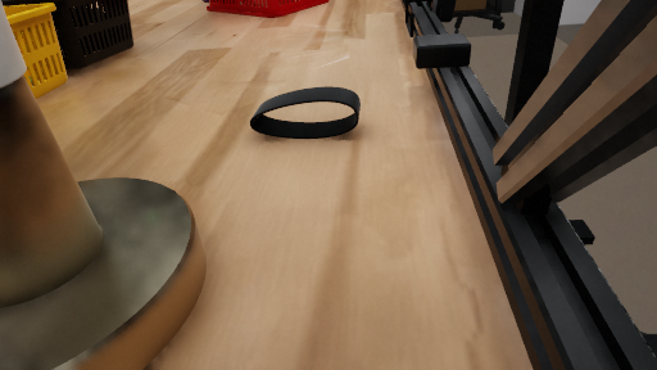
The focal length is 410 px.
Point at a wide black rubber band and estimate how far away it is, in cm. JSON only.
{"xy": [312, 129], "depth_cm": 23.8}
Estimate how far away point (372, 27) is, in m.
0.432
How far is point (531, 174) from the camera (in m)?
0.107
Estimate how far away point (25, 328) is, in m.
0.110
